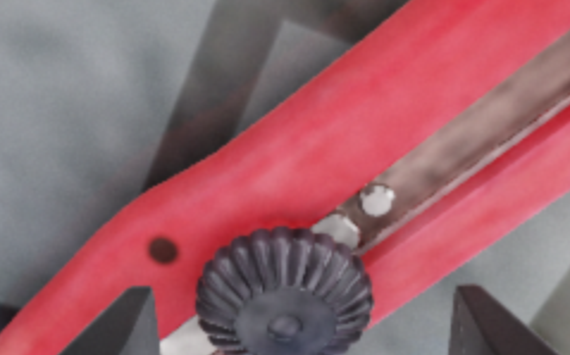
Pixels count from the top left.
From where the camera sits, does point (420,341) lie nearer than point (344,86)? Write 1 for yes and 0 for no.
0
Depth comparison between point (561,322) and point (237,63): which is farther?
point (561,322)
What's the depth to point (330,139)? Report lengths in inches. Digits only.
4.4
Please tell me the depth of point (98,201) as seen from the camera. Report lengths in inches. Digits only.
5.2
